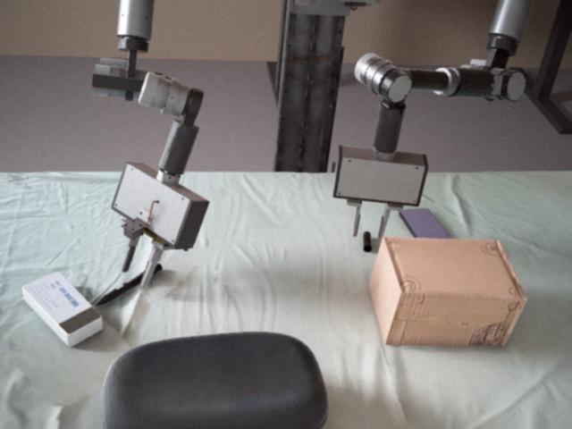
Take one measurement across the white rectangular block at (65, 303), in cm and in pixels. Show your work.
Actual size ≈ 6.8 cm
Edge pixels: (46, 323), (78, 292)
Size in pixels = √((78 − 46)² + (323 − 292)²) = 45 px
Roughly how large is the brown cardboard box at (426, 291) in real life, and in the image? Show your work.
Actual size ≈ 24.8 cm
Edge pixels: (370, 291), (524, 291)
Size in pixels = 524 − 370 = 154 px
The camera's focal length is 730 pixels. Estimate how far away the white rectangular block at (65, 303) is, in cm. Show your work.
Depth = focal length × actual size ÷ size in pixels = 730 × 6.8 ÷ 45 = 110.3 cm
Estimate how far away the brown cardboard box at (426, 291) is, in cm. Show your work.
Depth = focal length × actual size ÷ size in pixels = 730 × 24.8 ÷ 154 = 117.6 cm
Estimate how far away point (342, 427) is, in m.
1.022
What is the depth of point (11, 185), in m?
1.421
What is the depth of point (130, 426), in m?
0.879
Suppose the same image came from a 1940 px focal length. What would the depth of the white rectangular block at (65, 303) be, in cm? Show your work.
Depth = focal length × actual size ÷ size in pixels = 1940 × 6.8 ÷ 45 = 293.2 cm
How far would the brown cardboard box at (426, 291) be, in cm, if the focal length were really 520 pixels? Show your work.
Depth = focal length × actual size ÷ size in pixels = 520 × 24.8 ÷ 154 = 83.7 cm
